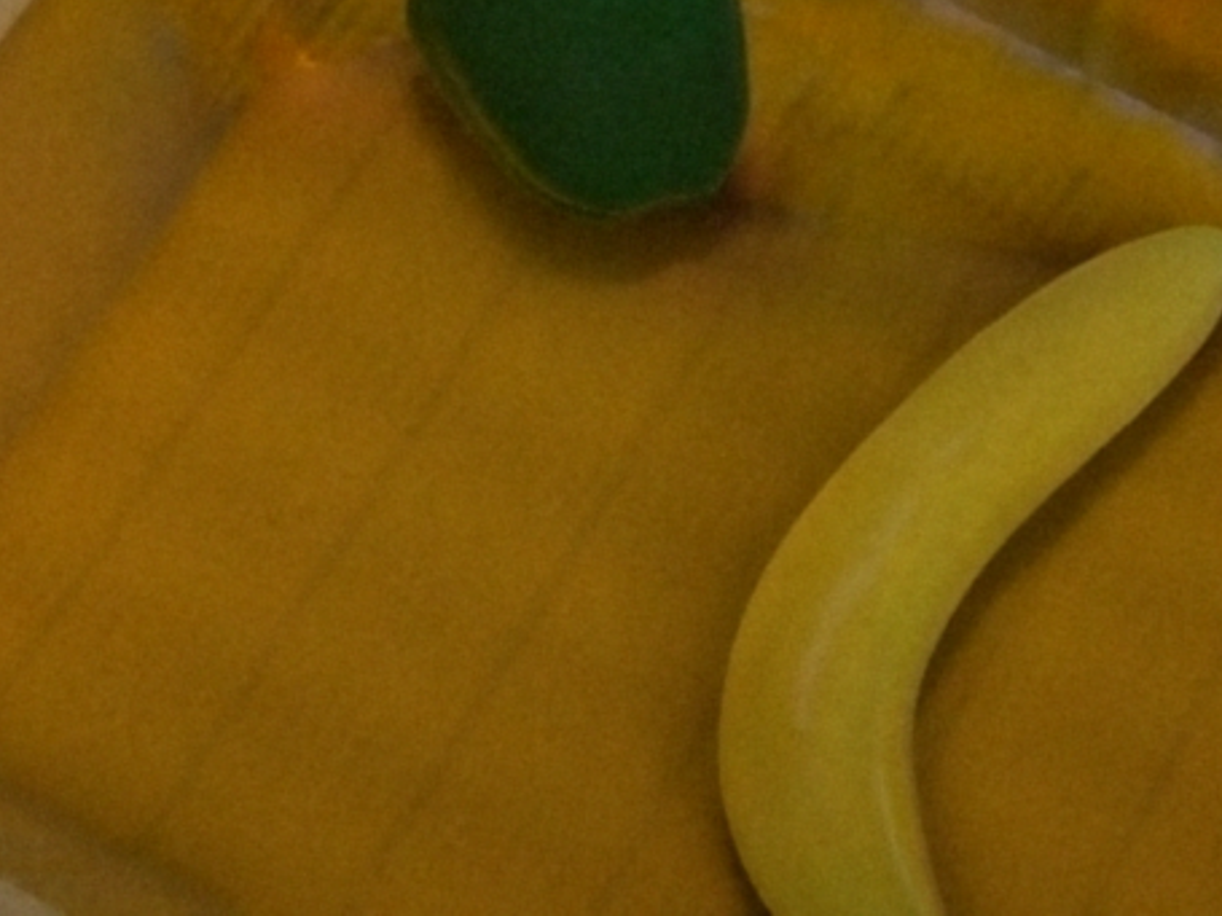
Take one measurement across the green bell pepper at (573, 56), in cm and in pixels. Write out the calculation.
Physical span ≈ 7.9 cm
Opposite edges: (405, 21), (751, 93)
Span in pixels = √((751 - 405)² + (93 - 21)²) = 353 px
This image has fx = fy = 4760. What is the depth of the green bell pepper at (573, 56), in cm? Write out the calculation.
Depth = focal length · physical span / span in pixels = 4760 · 7.9 / 353 = 106.5 cm
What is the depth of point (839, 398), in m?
1.05
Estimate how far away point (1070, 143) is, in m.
1.08
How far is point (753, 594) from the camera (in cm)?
100.6
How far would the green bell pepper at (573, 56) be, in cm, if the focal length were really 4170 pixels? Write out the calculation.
Depth = focal length · physical span / span in pixels = 4170 · 7.9 / 353 = 93.3 cm
